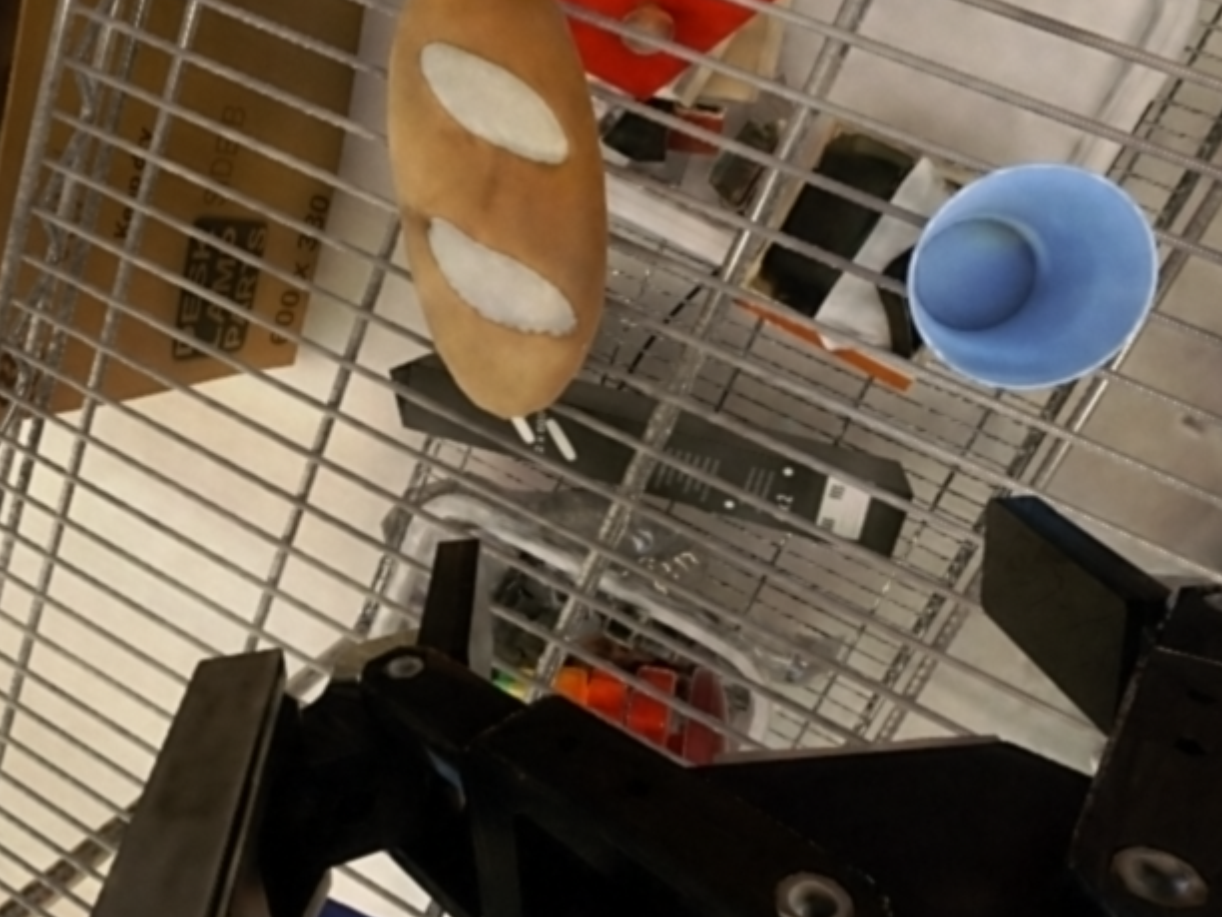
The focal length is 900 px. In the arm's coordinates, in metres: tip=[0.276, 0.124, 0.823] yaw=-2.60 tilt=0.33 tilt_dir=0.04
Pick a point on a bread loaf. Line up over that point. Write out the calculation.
Bread loaf: at (514, 56)
Spot straight below the gripper: (798, 314)
Gap right in the picture ~ -0.059 m
Gap up in the picture ~ 0.113 m
Picture right, in the arm's axes = (cos(yaw), sin(yaw)) = (cos(-2.60), sin(-2.60)) = (-0.857, -0.516)
Picture up, in the arm's axes = (-sin(yaw), cos(yaw)) = (0.516, -0.857)
Move = gap right * picture right + gap up * picture up = -0.059 * (-0.857, -0.516) + 0.113 * (0.516, -0.857) = (0.109, -0.066) m
New position = tip + move = (0.276, 0.124) + (0.109, -0.066) = (0.385, 0.058) m
Length of the move = sqrt(0.109**2 + (-0.066)**2) = 0.127 m
Lined up before the move (within 0.02 m)? 0.127 >= 0.02, so no
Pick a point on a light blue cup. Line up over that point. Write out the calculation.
Light blue cup: at (993, 288)
Spot straight below the gripper: (798, 314)
Gap right in the picture ~ 0.068 m
Gap up in the picture ~ 0.037 m
Picture right, in the arm's axes = (cos(yaw), sin(yaw)) = (cos(-2.60), sin(-2.60)) = (-0.857, -0.516)
Picture up, in the arm's axes = (-sin(yaw), cos(yaw)) = (0.516, -0.857)
Move = gap right * picture right + gap up * picture up = 0.068 * (-0.857, -0.516) + 0.037 * (0.516, -0.857) = (-0.039, -0.067) m
New position = tip + move = (0.276, 0.124) + (-0.039, -0.067) = (0.237, 0.057) m
Length of the move = sqrt((-0.039)**2 + (-0.067)**2) = 0.078 m
Lined up before the move (within 0.02 m)? 0.078 >= 0.02, so no
